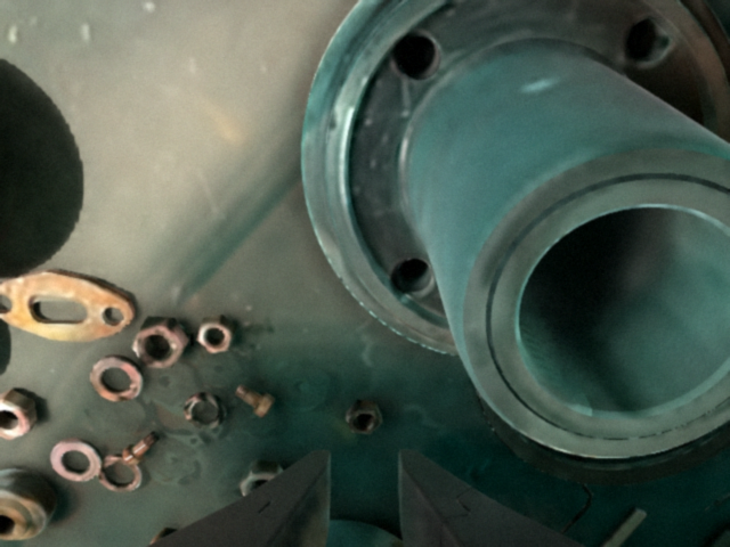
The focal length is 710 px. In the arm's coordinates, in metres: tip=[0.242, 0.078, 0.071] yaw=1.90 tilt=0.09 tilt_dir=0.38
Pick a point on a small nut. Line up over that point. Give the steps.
Small nut: pixel (359, 403)
Where the gripper would land: (364, 408)
Error right in the picture ≈ -0.002 m
Error up in the picture ≈ 0.004 m
Picture right, in the arm's axes = (cos(yaw), sin(yaw)) = (cos(1.90), sin(1.90)) = (-0.323, 0.946)
Picture up, in the arm's axes = (-sin(yaw), cos(yaw)) = (-0.946, -0.323)
Move = error right × picture right + error up × picture up = -0.002 × (-0.323, 0.946) + 0.004 × (-0.946, -0.323) = (-0.003, -0.003) m
Goal = tip + move = (0.242, 0.078) + (-0.003, -0.003) = (0.239, 0.075) m
Distance to move = √((-0.003)² + (-0.003)²) = 0.004 m
Lined up before the move (within 0.02 m)? 0.004 < 0.02, so yes
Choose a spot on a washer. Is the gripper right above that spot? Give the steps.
Washer: pixel (115, 394)
Where the gripper would land: (364, 408)
Error right in the picture ≈ -0.068 m
Error up in the picture ≈ 0.006 m
Picture right, in the arm's axes = (cos(yaw), sin(yaw)) = (cos(1.90), sin(1.90)) = (-0.323, 0.946)
Picture up, in the arm's axes = (-sin(yaw), cos(yaw)) = (-0.946, -0.323)
Move = error right × picture right + error up × picture up = -0.068 × (-0.323, 0.946) + 0.006 × (-0.946, -0.323) = (0.016, -0.066) m
Goal = tip + move = (0.242, 0.078) + (0.016, -0.066) = (0.258, 0.012) m
Distance to move = √(0.016² + (-0.066)²) = 0.068 m
Lined up (within 0.02 m)? 0.068 ≥ 0.02, so no
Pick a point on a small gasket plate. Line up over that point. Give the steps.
Small gasket plate: pixel (21, 313)
Where the gripper would land: (364, 408)
Error right in the picture ≈ -0.088 m
Error up in the picture ≈ 0.031 m
Picture right, in the arm's axes = (cos(yaw), sin(yaw)) = (cos(1.90), sin(1.90)) = (-0.323, 0.946)
Picture up, in the arm's axes = (-sin(yaw), cos(yaw)) = (-0.946, -0.323)
Move = error right × picture right + error up × picture up = -0.088 × (-0.323, 0.946) + 0.031 × (-0.946, -0.323) = (-0.001, -0.093) m
Goal = tip + move = (0.242, 0.078) + (-0.001, -0.093) = (0.241, -0.015) m
Distance to move = √((-0.001)² + (-0.093)²) = 0.093 m
Lined up before the move (within 0.02 m)? 0.093 ≥ 0.02, so no
